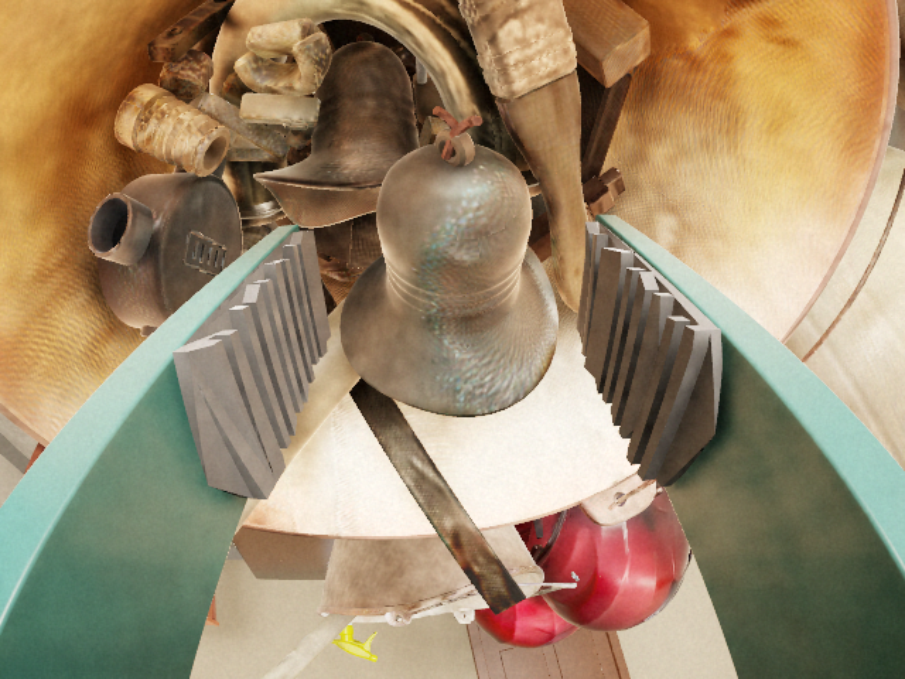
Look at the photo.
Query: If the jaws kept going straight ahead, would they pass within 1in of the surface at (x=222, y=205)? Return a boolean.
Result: False
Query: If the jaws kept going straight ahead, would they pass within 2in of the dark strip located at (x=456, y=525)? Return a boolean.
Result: False
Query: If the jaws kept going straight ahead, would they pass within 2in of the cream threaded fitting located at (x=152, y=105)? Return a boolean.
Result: False
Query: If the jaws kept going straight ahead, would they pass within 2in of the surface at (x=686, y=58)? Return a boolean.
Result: False
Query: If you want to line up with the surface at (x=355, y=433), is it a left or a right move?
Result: Left
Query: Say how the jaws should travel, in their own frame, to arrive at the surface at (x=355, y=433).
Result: Left: 0.042m, down: 0.103m, forward: 0.064m
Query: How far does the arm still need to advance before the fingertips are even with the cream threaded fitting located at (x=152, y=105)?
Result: 0.048m
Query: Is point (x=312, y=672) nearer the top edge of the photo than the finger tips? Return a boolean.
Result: False
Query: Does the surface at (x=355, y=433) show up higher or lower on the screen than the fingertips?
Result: Lower
